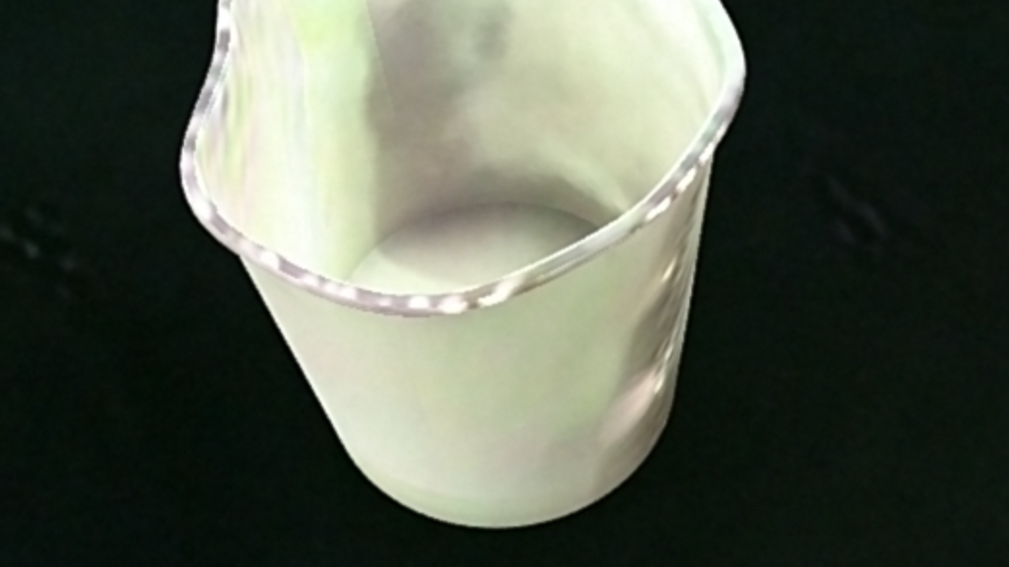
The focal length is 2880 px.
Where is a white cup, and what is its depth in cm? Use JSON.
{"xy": [502, 211], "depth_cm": 45.3}
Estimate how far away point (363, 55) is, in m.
0.420
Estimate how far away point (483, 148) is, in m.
0.443
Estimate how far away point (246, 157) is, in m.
0.389
